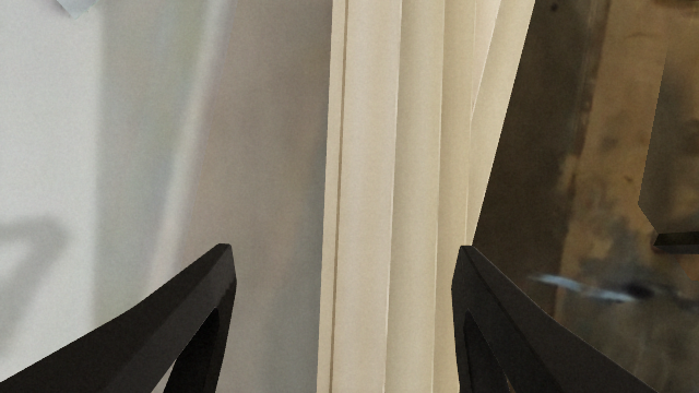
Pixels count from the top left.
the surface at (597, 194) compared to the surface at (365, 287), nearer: The surface at (365, 287).
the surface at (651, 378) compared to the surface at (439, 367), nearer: The surface at (439, 367).
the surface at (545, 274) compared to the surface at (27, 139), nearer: The surface at (27, 139).
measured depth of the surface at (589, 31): 107 centimetres.
